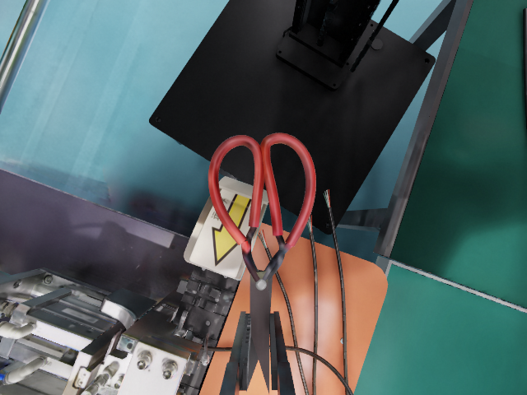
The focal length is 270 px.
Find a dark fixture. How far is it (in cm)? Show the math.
Location: (217, 300)
Endpoints: (178, 286), (230, 305)
Apparent size = √((230 - 178)² + (305 - 286)²) = 55 px
Real size ≈ 5.7 cm
Distance = focal length · real size / apparent size = 270 · 5.7 / 55 = 28.0 cm
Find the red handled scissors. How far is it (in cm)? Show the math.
Location: (257, 276)
Endpoints: (262, 140), (262, 371)
Apparent size = 371 - 140 = 231 px
Real size ≈ 15.7 cm
Distance = focal length · real size / apparent size = 270 · 15.7 / 231 = 18.4 cm
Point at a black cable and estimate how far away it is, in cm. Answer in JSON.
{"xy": [345, 333], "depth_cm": 28.2}
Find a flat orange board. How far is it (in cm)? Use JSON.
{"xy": [371, 279], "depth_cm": 29.1}
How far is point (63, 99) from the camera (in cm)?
97.2
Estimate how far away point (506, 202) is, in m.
0.321
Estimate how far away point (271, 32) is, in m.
0.657
